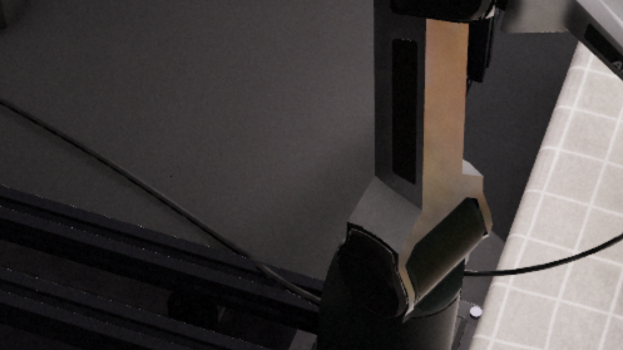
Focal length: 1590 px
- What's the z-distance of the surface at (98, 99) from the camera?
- around 136 cm
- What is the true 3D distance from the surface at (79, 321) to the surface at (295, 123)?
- around 27 cm
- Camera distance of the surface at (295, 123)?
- around 135 cm
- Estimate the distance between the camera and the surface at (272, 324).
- around 164 cm
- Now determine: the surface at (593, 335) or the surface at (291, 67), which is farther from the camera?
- the surface at (291, 67)
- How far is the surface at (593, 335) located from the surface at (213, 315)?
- around 32 cm
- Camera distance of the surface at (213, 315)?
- around 130 cm
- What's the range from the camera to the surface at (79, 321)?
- around 119 cm
